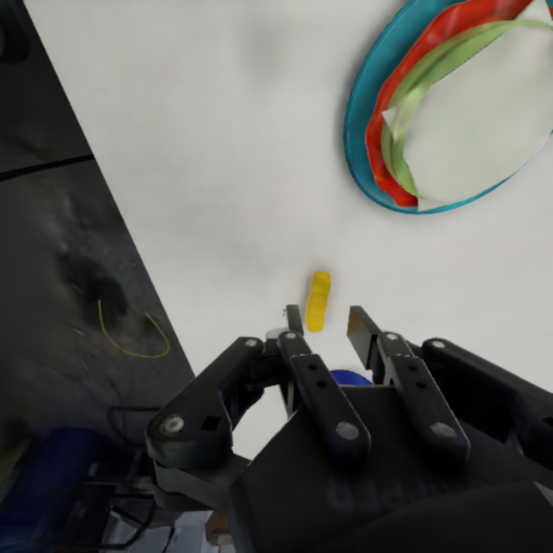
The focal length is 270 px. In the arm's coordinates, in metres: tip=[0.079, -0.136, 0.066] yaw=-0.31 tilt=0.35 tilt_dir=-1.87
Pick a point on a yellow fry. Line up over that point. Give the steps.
Yellow fry: pixel (320, 308)
Where the gripper would land: (317, 297)
Error right in the image ≈ 0.003 m
Error up in the image ≈ -0.010 m
Image right, in the arm's axes = (cos(yaw), sin(yaw)) = (cos(-0.31), sin(-0.31)) = (0.952, -0.305)
Image up, in the arm's axes = (-sin(yaw), cos(yaw)) = (0.305, 0.952)
Move = error right × image right + error up × image up = 0.003 × (0.952, -0.305) + (-0.010) × (0.305, 0.952) = (0.000, -0.010) m
New position = tip + move = (0.079, -0.136) + (0.000, -0.010) = (0.079, -0.146) m
Length of the move = √(0.000² + (-0.010)²) = 0.010 m
Lined up before moving (within 0.02 m)? 0.010 < 0.02, so yes
